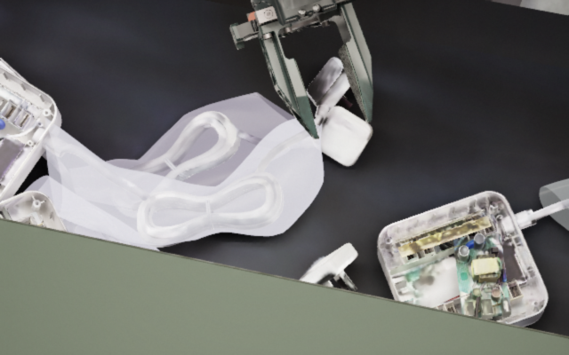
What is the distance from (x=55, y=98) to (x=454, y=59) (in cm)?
31.0

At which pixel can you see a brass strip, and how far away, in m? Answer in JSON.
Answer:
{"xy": [420, 243], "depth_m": 1.142}

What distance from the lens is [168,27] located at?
4.082 feet

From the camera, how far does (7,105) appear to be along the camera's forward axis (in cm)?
114.1

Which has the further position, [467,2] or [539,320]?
[467,2]

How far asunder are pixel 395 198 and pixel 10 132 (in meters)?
0.29

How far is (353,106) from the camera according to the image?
1.21m

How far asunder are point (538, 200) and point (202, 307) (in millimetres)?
696

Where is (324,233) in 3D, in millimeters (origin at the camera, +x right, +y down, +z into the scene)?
(29, 42, 1178)

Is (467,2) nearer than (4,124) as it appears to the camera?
No

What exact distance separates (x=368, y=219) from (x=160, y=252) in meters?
0.66

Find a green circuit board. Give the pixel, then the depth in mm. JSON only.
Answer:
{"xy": [487, 255], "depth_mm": 1130}

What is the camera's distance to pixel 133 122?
1.22 m

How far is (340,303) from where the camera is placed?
517 millimetres

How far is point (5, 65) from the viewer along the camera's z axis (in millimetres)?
1177

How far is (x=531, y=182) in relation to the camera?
46.65 inches

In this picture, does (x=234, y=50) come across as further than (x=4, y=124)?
Yes

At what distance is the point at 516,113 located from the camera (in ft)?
3.96

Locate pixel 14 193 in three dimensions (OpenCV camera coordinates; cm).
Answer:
(-19.4, 1.1, 114.3)
